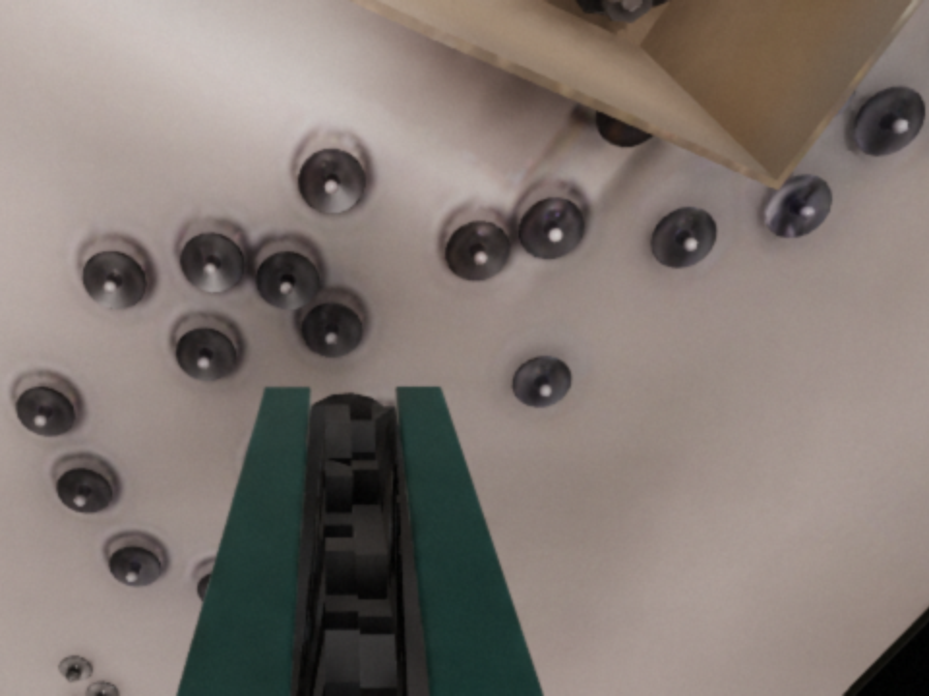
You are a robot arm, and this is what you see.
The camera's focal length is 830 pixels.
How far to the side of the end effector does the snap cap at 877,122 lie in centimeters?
9.2 centimetres right.
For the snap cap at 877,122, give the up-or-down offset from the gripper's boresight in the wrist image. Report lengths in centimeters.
1.7 centimetres up.
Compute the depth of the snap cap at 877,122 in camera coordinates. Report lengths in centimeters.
14.5 centimetres.
